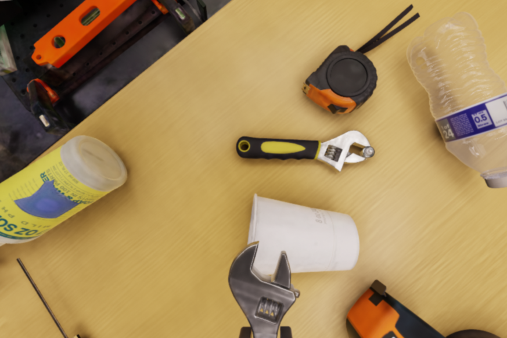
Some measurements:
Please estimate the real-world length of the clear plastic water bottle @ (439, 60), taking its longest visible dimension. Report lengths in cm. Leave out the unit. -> 18.5
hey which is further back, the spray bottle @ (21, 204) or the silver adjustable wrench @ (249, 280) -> spray bottle
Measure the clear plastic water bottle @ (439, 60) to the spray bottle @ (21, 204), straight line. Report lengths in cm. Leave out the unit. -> 46.1
